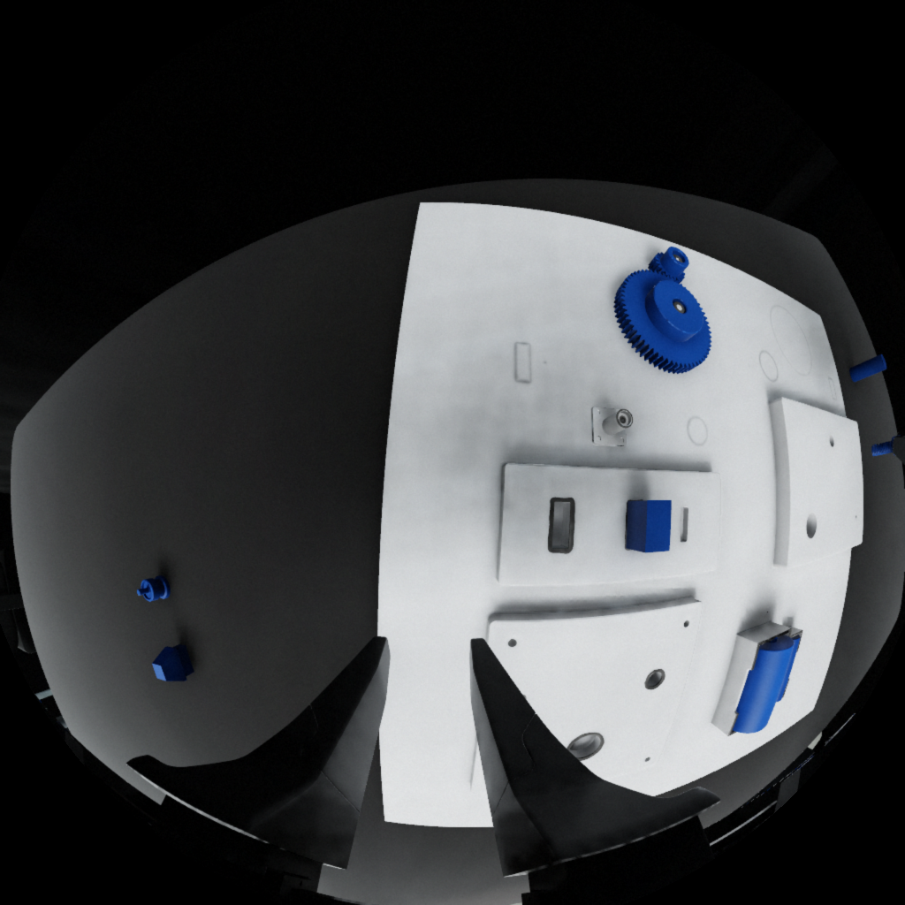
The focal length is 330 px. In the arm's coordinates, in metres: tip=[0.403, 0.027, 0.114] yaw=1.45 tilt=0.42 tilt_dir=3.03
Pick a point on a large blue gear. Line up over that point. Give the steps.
Large blue gear: pixel (640, 293)
Going straight down, the gripper lands at: (436, 609)
Gap right in the picture: about 0.108 m
Gap up in the picture: about 0.152 m
Picture right, in the arm's axes = (cos(yaw), sin(yaw)) = (cos(1.45), sin(1.45)) = (0.121, 0.993)
Picture up, in the arm's axes = (-sin(yaw), cos(yaw)) = (-0.993, 0.121)
Move = gap right * picture right + gap up * picture up = 0.108 * (0.121, 0.993) + 0.152 * (-0.993, 0.121) = (-0.138, 0.126) m
New position = tip + move = (0.403, 0.027) + (-0.138, 0.126) = (0.265, 0.153) m
Distance to move = sqrt((-0.138)^2 + 0.126^2) = 0.187 m
Already lined up (within 0.02 m)? 0.187 >= 0.02, so no
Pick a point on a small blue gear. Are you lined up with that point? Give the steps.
Small blue gear: pixel (664, 262)
Going straight down, the gripper lands at: (436, 609)
Gap right in the picture: about 0.131 m
Gap up in the picture: about 0.177 m
Picture right, in the arm's axes = (cos(yaw), sin(yaw)) = (cos(1.45), sin(1.45)) = (0.121, 0.993)
Picture up, in the arm's axes = (-sin(yaw), cos(yaw)) = (-0.993, 0.121)
Move = gap right * picture right + gap up * picture up = 0.131 * (0.121, 0.993) + 0.177 * (-0.993, 0.121) = (-0.160, 0.151) m
New position = tip + move = (0.403, 0.027) + (-0.160, 0.151) = (0.243, 0.178) m
Distance to move = sqrt((-0.160)^2 + 0.151^2) = 0.220 m
Lined up (within 0.02 m)? 0.220 >= 0.02, so no
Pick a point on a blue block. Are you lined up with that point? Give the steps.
Blue block: pixel (174, 659)
Going straight down, the gripper lands at: (436, 609)
Gap right in the picture: about -0.153 m
Gap up in the picture: about -0.053 m
Picture right, in the arm's axes = (cos(yaw), sin(yaw)) = (cos(1.45), sin(1.45)) = (0.121, 0.993)
Picture up, in the arm's axes = (-sin(yaw), cos(yaw)) = (-0.993, 0.121)
Move = gap right * picture right + gap up * picture up = -0.153 * (0.121, 0.993) + (-0.053) * (-0.993, 0.121) = (0.034, -0.158) m
New position = tip + move = (0.403, 0.027) + (0.034, -0.158) = (0.437, -0.131) m
Distance to move = sqrt(0.034^2 + (-0.158)^2) = 0.162 m
Lined up (within 0.02 m)? 0.162 >= 0.02, so no
